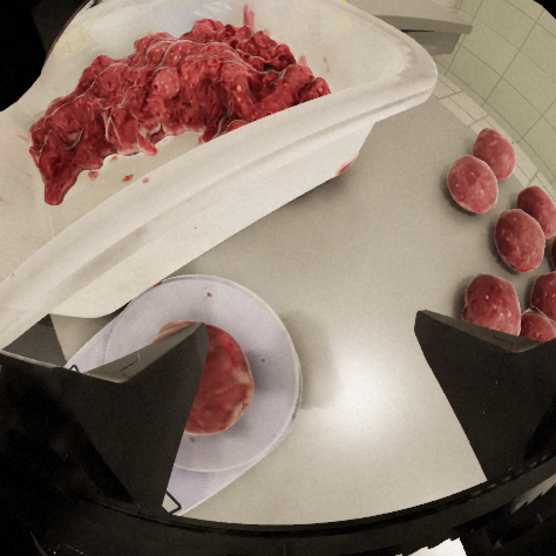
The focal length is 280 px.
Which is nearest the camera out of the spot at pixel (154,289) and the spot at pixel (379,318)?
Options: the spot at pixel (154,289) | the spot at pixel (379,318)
the spot at pixel (154,289)

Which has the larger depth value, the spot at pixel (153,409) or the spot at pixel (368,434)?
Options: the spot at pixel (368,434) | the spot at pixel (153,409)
the spot at pixel (368,434)

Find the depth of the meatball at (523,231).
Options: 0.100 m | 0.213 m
0.213 m

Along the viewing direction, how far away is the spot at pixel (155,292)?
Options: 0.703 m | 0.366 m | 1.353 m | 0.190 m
0.190 m

